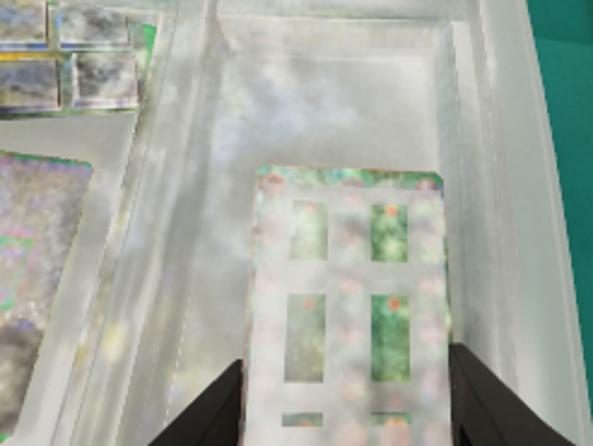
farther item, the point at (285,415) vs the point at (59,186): The point at (59,186).
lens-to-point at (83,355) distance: 129mm.
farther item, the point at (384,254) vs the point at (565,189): The point at (565,189).
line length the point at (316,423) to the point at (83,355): 56mm.
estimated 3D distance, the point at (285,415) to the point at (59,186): 84mm.
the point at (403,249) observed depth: 111mm.
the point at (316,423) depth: 103mm.
